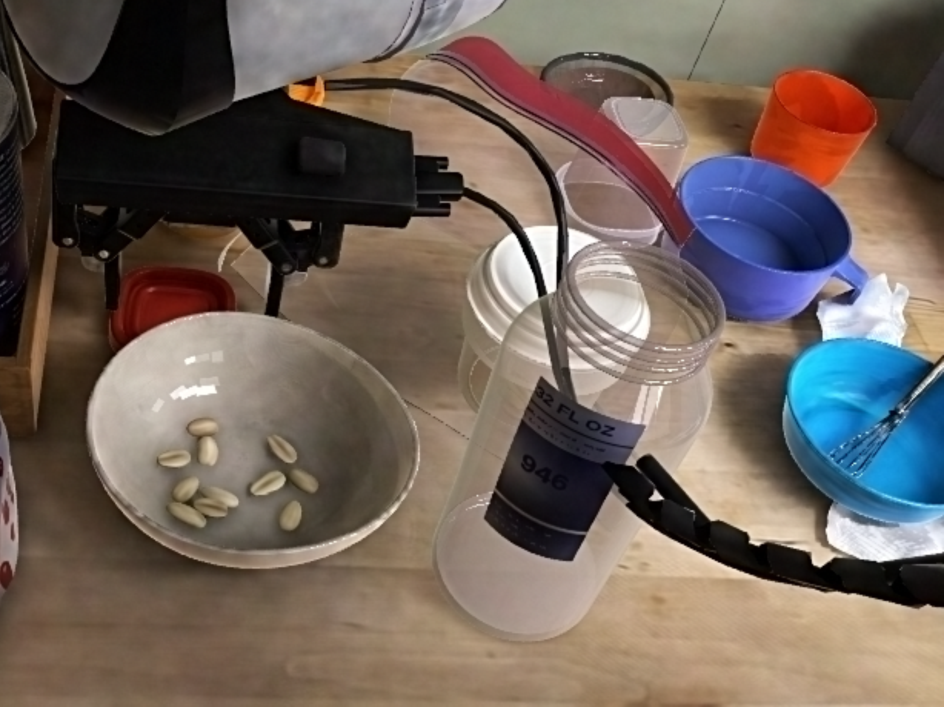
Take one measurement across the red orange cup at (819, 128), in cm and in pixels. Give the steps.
Physical span ≈ 6.7 cm
Edge pixels: (766, 104), (859, 146)
Span in the image = √((859 − 766)² + (146 − 104)²) = 102 px
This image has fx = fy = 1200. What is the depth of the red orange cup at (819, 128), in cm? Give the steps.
Depth = focal length × physical span / span in the image = 1200 × 6.7 / 102 = 78.8 cm
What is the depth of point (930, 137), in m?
0.86
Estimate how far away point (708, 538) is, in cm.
36.6
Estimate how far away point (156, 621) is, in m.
0.54
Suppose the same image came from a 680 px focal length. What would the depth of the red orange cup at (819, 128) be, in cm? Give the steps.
Depth = focal length × physical span / span in the image = 680 × 6.7 / 102 = 44.7 cm
